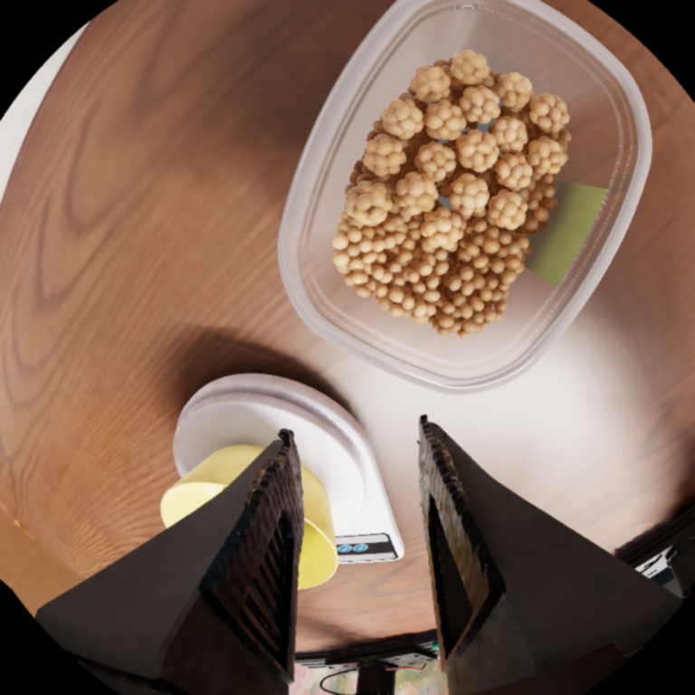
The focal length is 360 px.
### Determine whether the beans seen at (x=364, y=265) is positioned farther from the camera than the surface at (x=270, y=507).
yes

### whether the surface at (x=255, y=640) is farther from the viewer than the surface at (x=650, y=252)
no

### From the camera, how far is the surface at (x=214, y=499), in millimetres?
About 62 millimetres from the camera.

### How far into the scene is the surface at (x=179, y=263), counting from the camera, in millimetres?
It's about 212 millimetres away.

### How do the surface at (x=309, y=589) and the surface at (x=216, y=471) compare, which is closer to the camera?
It's the surface at (x=216, y=471).

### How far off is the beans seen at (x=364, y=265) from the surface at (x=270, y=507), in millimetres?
Looks like 121 millimetres.

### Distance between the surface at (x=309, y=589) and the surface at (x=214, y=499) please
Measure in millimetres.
Just about 411 millimetres.

